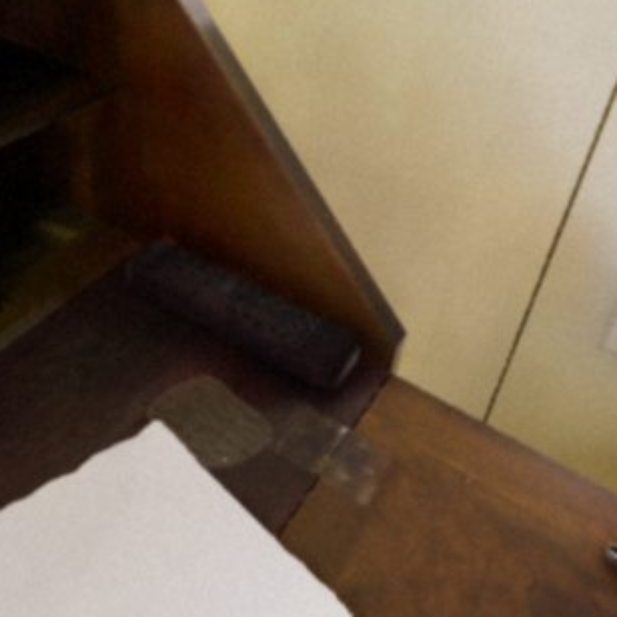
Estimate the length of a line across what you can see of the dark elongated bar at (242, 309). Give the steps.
Physical size: about 4.5 cm
Opposite edges: (228, 338), (255, 284)
Size in pixels = sqrt((255 - 228)^2 + (338 - 284)^2) = 60 px
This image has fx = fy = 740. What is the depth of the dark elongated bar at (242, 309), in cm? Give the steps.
Depth = focal length * physical size / size in pixels = 740 * 4.5 / 60 = 55.5 cm
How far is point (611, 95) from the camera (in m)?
0.782
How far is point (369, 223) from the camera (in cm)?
103.8
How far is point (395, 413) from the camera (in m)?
0.477
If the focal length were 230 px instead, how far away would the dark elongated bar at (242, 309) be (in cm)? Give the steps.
Depth = focal length * physical size / size in pixels = 230 * 4.5 / 60 = 17.2 cm
